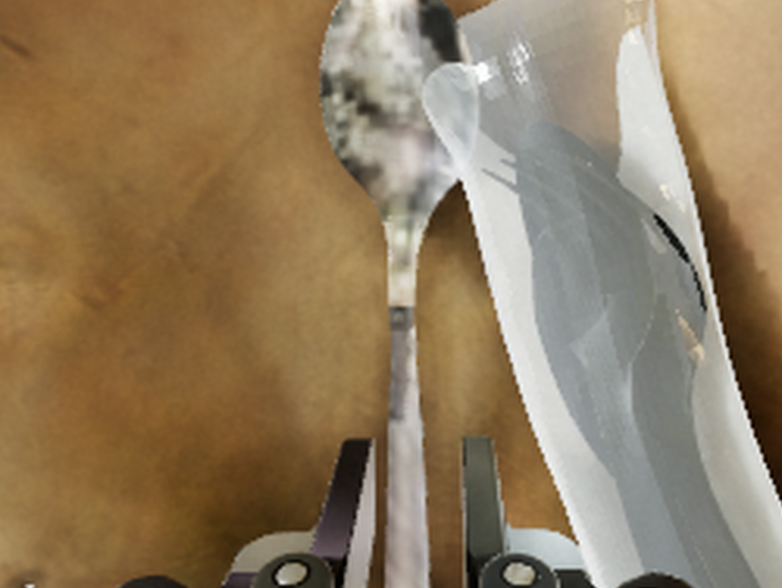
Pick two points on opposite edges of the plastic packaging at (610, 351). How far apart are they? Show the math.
Physical size ≈ 4.3 cm
Edges: (516, 377), (719, 323)
Apparent size = sqrt((719 - 516)^2 + (377 - 323)^2) = 210 px
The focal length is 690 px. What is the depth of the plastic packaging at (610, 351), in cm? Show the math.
Depth = focal length * physical size / apparent size = 690 * 4.3 / 210 = 14.1 cm
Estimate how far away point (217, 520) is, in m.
0.162
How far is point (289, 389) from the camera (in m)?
0.167
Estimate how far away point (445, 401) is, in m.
0.173
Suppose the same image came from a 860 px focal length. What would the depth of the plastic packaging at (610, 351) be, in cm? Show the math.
Depth = focal length * physical size / apparent size = 860 * 4.3 / 210 = 17.6 cm
